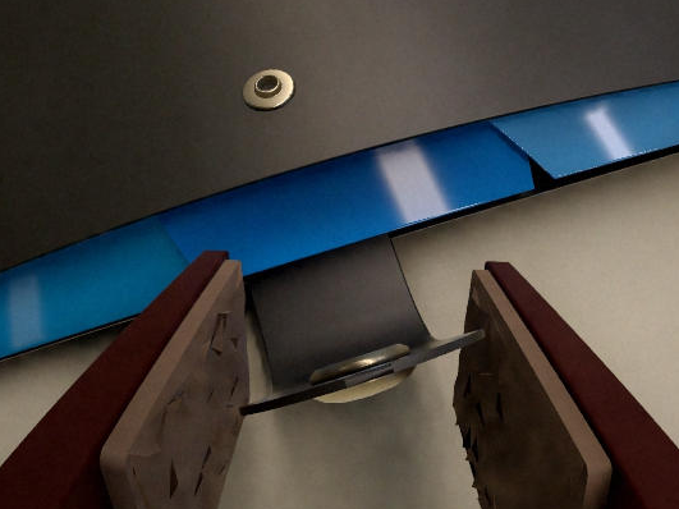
Determine whether the spot at pixel <133, 328> is positioned farther from the camera than the spot at pixel <576, 247>. Yes or no? -> No.
how far away is the spot at pixel <319, 65> from the camera in this shot
Tell me briefly. -> Maybe 3.7 inches.
Is the distance from the camera to the spot at pixel <546, 487> smaller than the distance from the camera to the spot at pixel <301, 191>? Yes or no? -> Yes.
